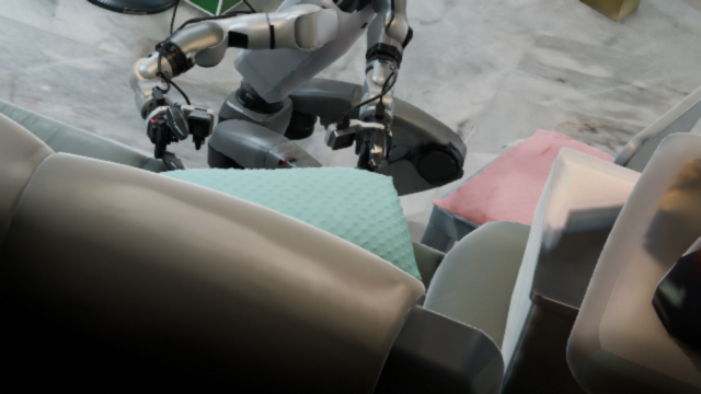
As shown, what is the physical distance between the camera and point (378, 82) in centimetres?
474.2

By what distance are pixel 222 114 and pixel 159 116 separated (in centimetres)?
49.4

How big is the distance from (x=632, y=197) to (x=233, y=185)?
2.788ft

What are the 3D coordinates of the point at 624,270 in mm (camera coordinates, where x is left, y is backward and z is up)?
(-386, -3677, -104)

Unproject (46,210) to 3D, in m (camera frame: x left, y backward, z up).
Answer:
(0.422, -3.628, -0.019)

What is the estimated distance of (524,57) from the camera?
6126 millimetres

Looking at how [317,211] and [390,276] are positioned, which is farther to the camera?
[317,211]

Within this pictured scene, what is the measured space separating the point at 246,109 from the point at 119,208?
1443 mm

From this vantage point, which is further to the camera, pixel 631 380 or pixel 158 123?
pixel 158 123

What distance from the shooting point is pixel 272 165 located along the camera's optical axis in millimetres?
4912

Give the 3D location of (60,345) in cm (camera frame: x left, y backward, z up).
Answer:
(41.2, -372.0, -21.1)

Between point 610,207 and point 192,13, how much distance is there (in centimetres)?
208.2

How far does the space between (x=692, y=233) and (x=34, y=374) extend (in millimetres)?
965

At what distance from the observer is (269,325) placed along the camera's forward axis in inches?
141.36

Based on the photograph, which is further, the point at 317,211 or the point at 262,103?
the point at 262,103

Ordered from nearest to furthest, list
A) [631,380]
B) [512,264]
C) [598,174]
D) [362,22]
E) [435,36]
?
[631,380]
[598,174]
[512,264]
[362,22]
[435,36]

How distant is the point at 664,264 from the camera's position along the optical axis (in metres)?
3.675

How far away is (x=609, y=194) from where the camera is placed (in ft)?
13.380

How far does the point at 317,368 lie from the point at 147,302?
25.3 centimetres

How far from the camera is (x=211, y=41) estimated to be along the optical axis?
472.1cm

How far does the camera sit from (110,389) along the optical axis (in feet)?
12.257

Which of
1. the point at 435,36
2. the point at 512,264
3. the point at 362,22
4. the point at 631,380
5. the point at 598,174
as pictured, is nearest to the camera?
the point at 631,380

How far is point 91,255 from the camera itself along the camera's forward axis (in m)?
3.617
